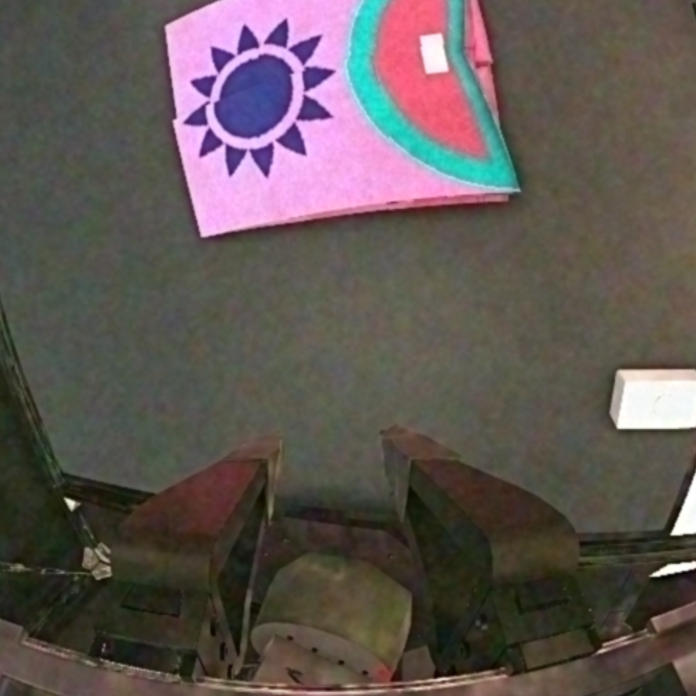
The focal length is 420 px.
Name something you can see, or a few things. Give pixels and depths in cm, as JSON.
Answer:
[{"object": "white box", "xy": [654, 397], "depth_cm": 23.4}]

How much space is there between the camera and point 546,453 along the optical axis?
0.292 meters

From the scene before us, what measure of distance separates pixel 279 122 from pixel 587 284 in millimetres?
217

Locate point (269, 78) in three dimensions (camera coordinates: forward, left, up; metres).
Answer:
(0.224, 0.045, 0.168)

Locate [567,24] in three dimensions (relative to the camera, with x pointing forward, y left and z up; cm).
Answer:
(18.6, -14.0, 20.0)

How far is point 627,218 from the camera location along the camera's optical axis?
0.222 metres

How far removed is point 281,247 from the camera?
0.289 m

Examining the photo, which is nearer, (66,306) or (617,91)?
(617,91)

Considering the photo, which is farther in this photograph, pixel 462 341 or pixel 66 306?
pixel 66 306

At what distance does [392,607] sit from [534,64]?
397 mm

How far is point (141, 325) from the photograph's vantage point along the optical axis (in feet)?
1.137

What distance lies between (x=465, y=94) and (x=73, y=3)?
36.5 centimetres

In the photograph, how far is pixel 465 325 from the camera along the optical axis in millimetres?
276

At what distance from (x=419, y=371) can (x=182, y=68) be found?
0.898 ft

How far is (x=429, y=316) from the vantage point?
11.03 inches

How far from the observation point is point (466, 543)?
78 millimetres

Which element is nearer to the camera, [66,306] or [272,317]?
[272,317]

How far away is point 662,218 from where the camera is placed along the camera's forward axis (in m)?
0.214
